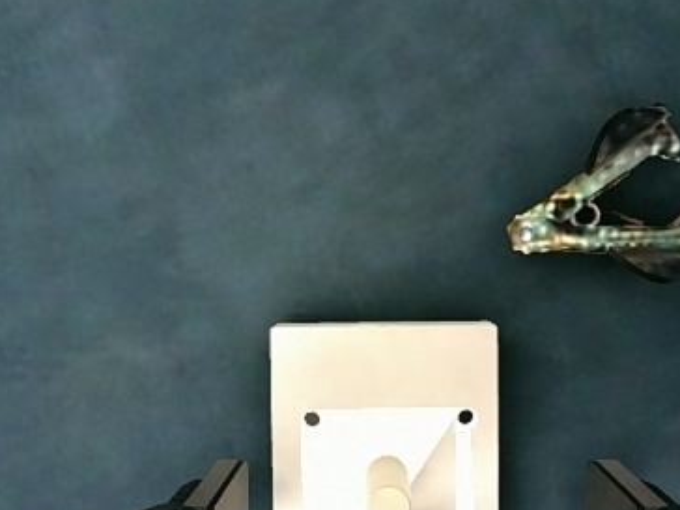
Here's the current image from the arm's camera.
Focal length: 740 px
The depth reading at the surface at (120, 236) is 0.204 meters.
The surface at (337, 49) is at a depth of 0.201 meters.
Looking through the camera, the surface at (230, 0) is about 0.203 meters away.
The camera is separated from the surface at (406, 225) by 0.200 meters.
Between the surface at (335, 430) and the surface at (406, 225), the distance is 0.058 meters.
